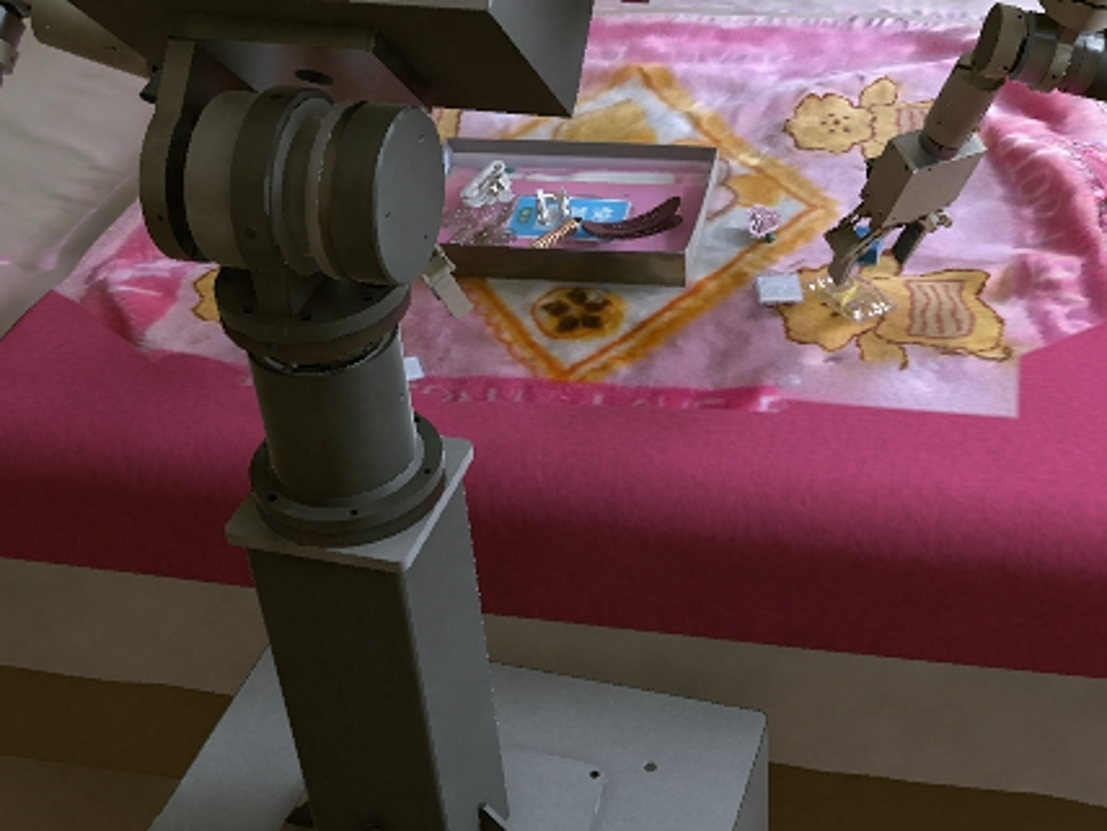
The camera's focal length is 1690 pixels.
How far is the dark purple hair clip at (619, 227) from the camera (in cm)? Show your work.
Real span: about 9.3 cm
Edges: (590, 235), (674, 213)
Span in pixels = sqrt((674 - 590)^2 + (235 - 213)^2) = 87 px
Distance = focal length * real span / span in pixels = 1690 * 9.3 / 87 = 180.7 cm
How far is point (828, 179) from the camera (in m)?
1.871
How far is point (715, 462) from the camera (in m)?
1.495
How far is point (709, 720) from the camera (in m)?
1.532
